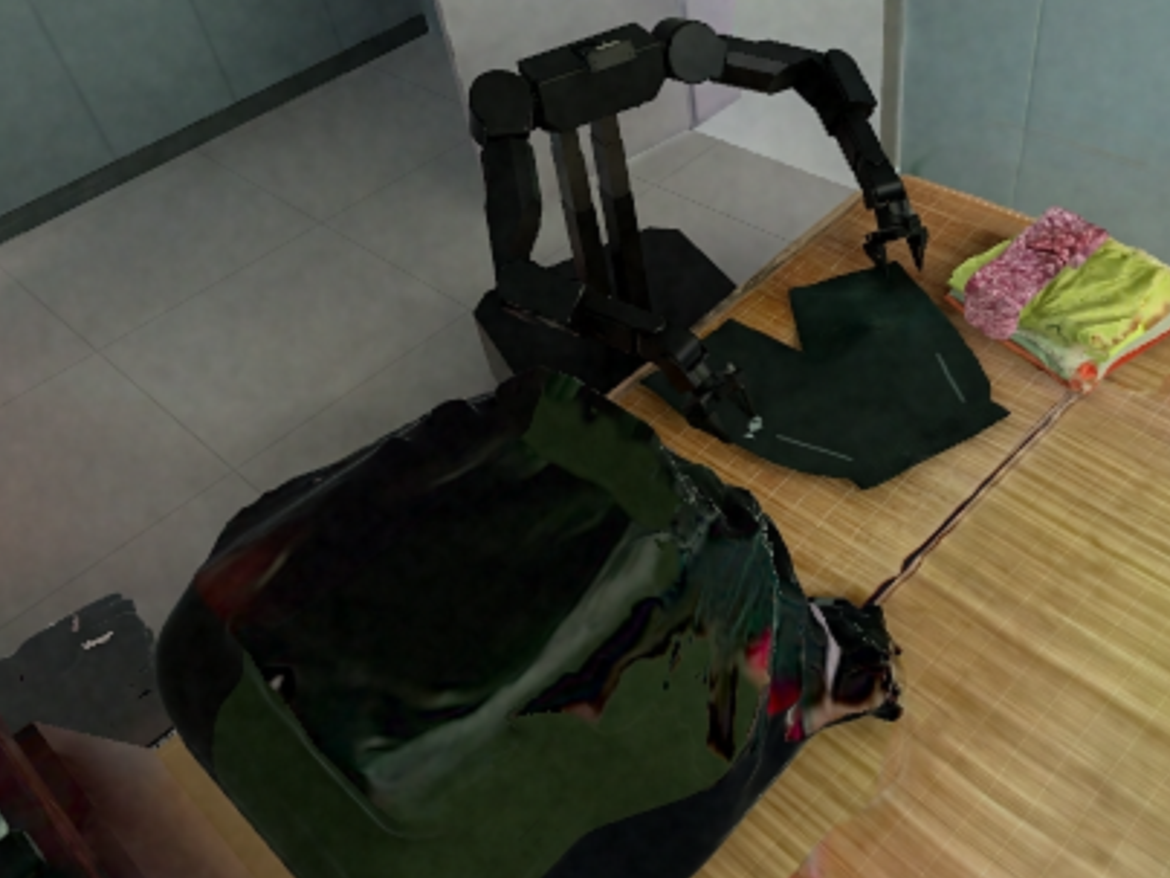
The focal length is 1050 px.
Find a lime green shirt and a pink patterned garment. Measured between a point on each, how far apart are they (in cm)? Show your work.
Lime green shirt: pixel (1081, 320), depth ≈ 189.1 cm
Pink patterned garment: pixel (1046, 247), depth ≈ 198.8 cm
Offset in the image plane ≈ 15.0 cm
Depth offset = 198.8 - 189.1 = 9.7 cm
Distance = sqrt(offset in the image plane^2 + depth offset^2) = sqrt(15.0^2 + 9.7^2) = 17.9 cm
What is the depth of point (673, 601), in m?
1.28
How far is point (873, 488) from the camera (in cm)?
180.8
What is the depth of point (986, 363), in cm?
199.6
